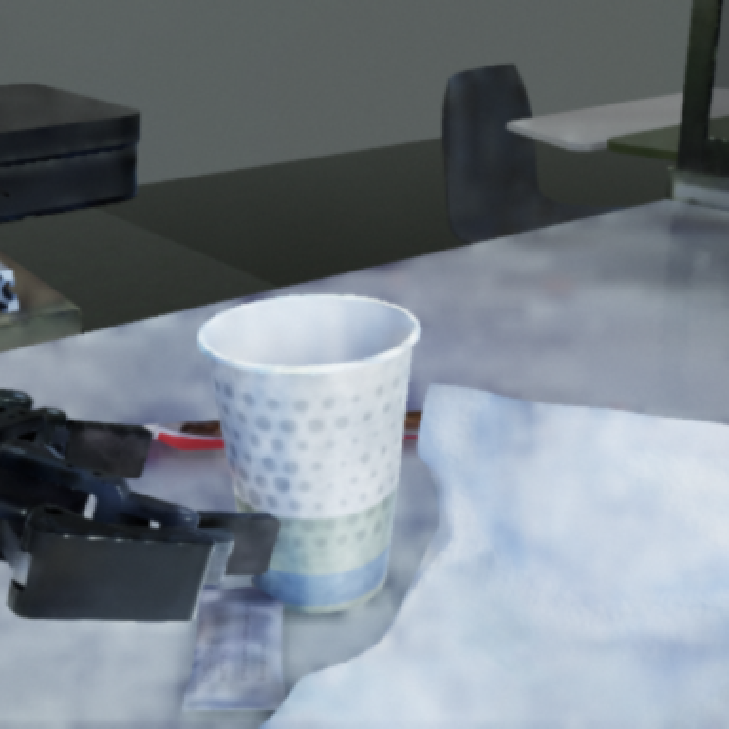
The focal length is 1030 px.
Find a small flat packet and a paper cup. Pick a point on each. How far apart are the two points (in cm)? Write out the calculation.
Small flat packet: at (217, 680), depth ≈ 37.8 cm
Paper cup: at (331, 355), depth ≈ 45.2 cm
Difference across the image ≈ 12.8 cm
Depth difference = 45.2 − 37.8 = 7.4 cm
Straight-line distance = √(difference across the image² + depth difference²) = √(12.8² + 7.4²) = 14.8 cm
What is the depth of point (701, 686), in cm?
35.3
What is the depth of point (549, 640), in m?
0.389
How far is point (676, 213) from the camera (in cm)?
103.1
